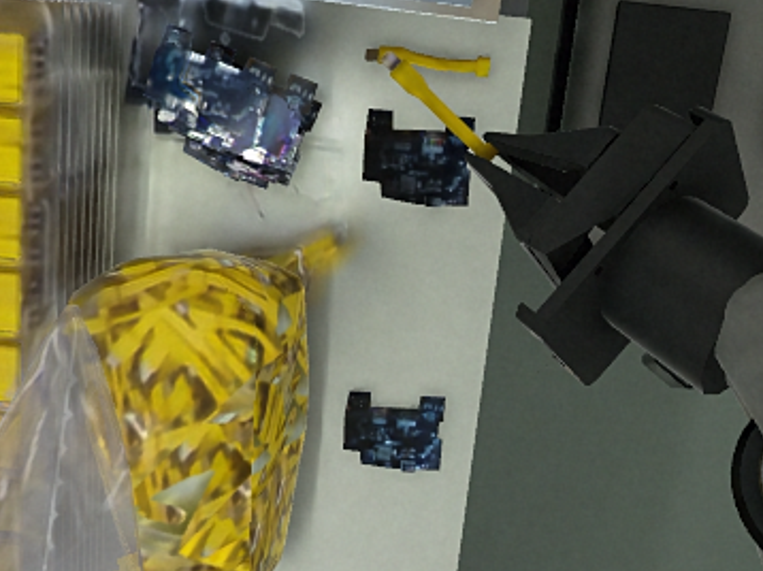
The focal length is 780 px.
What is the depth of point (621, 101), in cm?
102.7
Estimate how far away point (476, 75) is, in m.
0.419
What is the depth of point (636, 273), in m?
0.268
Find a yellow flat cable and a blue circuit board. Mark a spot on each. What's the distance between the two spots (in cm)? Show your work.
Yellow flat cable: pixel (408, 82), depth ≈ 33.6 cm
Blue circuit board: pixel (222, 99), depth ≈ 40.1 cm
Offset across the image ≈ 9.7 cm
Depth offset = 40.1 − 33.6 = 6.5 cm
Distance = √(offset across the image² + depth offset²) = √(9.7² + 6.5²) = 11.7 cm
